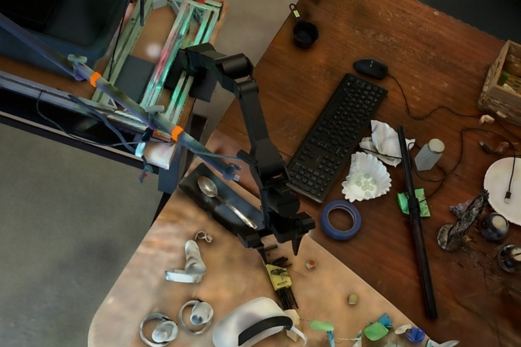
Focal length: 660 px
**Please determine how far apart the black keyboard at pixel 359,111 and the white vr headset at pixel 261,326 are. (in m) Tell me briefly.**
Close to 0.76 meters.

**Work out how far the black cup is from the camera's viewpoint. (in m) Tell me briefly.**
I'd say 2.08 meters.

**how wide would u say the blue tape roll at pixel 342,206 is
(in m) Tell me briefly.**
That'd be about 0.11 meters.

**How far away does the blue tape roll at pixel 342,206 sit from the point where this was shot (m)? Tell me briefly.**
I'd say 1.84 meters.

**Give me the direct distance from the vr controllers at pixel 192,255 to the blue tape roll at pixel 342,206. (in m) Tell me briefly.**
My estimate is 0.45 meters.

